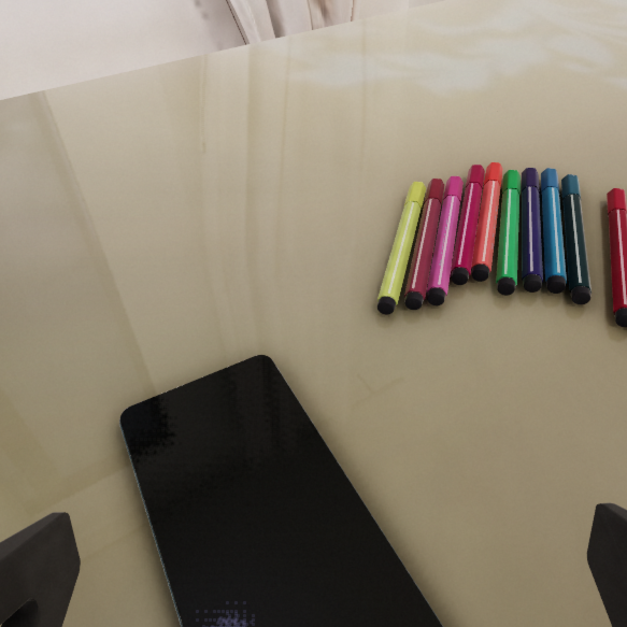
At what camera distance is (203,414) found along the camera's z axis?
22.9 centimetres

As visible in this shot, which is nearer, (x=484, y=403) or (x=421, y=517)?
(x=421, y=517)

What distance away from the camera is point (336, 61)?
0.586 m

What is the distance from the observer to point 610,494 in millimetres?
206

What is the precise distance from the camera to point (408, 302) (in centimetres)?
28.1

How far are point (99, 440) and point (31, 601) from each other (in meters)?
0.150

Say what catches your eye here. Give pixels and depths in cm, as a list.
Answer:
- purple marker [531,243]: 30.9 cm
- dark red marker [418,284]: 28.5 cm
- black smartphone [319,606]: 17.2 cm
- dark green marker [580,286]: 28.0 cm

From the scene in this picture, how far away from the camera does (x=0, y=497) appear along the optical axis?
0.213 meters

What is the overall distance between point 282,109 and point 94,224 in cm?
22.5

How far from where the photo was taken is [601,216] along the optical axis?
1.133 feet

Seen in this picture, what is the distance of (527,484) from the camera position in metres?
0.210

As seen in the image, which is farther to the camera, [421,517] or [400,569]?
[421,517]

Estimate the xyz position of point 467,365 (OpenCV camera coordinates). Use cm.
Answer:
(7.5, 2.5, 25.6)

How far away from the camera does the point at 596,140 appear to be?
425mm

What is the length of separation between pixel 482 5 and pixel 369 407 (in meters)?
0.731

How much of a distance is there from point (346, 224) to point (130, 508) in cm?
21.8

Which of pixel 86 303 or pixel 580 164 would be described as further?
pixel 580 164

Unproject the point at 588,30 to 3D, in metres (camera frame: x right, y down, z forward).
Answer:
(0.341, -0.351, 0.641)
